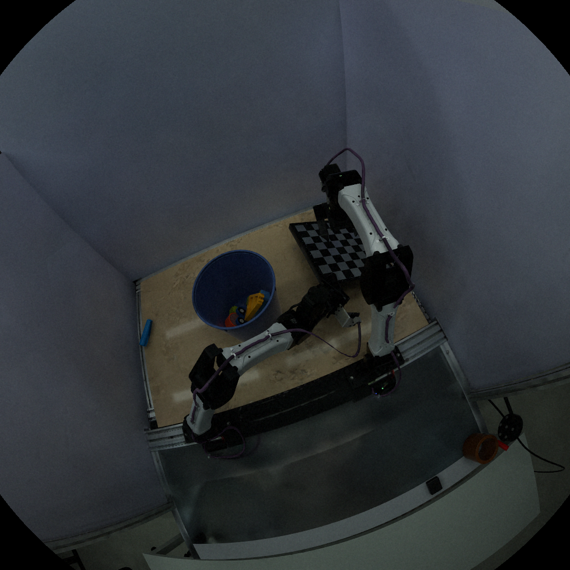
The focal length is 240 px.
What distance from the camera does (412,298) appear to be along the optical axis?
83.5cm

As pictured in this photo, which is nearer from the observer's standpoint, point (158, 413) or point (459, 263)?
point (459, 263)

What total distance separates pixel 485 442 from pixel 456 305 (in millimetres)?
510

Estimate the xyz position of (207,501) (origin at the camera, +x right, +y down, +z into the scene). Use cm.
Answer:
(-27.3, 76.2, 58.5)

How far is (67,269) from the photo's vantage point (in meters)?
0.646

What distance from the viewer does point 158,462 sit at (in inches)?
26.26

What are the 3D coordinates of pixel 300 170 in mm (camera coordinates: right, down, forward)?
(67, -481, 948)

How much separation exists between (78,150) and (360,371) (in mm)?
1179

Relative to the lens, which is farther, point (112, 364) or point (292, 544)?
point (112, 364)

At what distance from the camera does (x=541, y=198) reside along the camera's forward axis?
0.811ft

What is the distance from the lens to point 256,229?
3.706 feet

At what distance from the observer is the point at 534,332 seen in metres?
0.344

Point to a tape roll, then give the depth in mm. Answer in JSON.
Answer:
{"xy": [490, 456], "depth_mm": 437}

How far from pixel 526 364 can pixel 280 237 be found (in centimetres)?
101.8

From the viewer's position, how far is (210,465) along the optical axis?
0.655 meters

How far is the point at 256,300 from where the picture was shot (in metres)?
0.804

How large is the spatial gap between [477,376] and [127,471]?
1220mm
